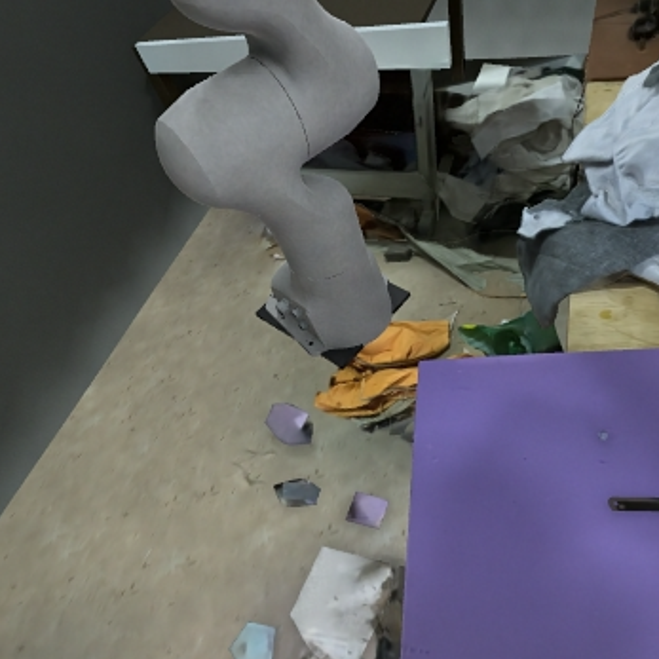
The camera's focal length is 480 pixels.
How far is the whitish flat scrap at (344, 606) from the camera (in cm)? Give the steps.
Physical size: about 20.9 cm
Edge pixels: (303, 587), (377, 621)
Size in pixels = sqrt((377 - 303)^2 + (621 - 587)^2) = 81 px
Distance from the camera = focal length * physical size / size in pixels = 480 * 20.9 / 81 = 123.9 cm
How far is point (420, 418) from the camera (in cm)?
51.3
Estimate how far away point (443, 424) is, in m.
0.504
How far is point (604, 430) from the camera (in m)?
0.466
